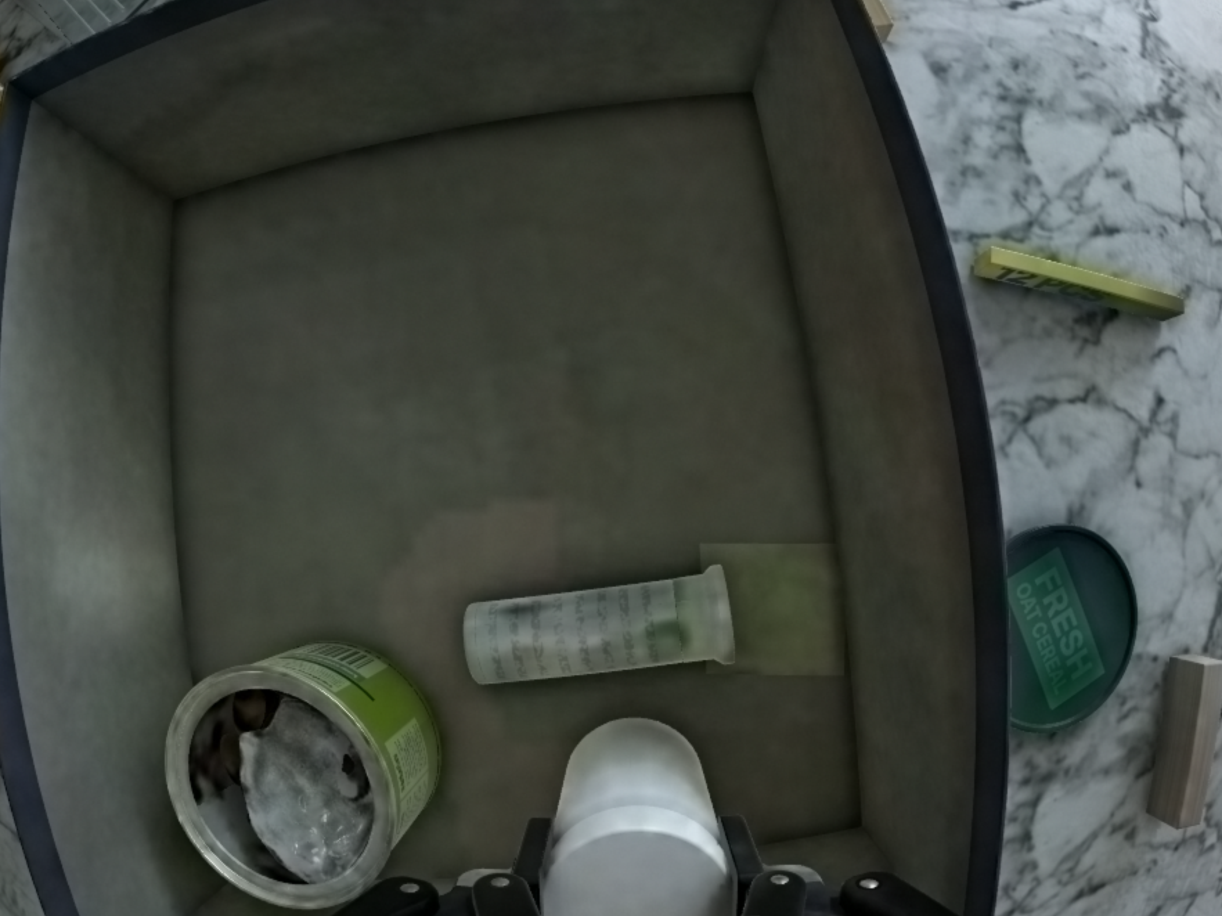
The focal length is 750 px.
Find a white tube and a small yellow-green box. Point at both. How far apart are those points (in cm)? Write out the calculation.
White tube: pixel (648, 628), depth ~ 23.5 cm
Small yellow-green box: pixel (1042, 270), depth ~ 25.9 cm
Gap across the image ~ 20.4 cm
Depth gap = 25.9 - 23.5 = 2.4 cm
Straight-line distance = sqrt(gap across the image**2 + depth gap**2) = sqrt(20.4**2 + 2.4**2) = 20.5 cm
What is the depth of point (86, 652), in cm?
20.6
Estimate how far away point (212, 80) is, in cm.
21.1
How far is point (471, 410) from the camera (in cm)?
27.3
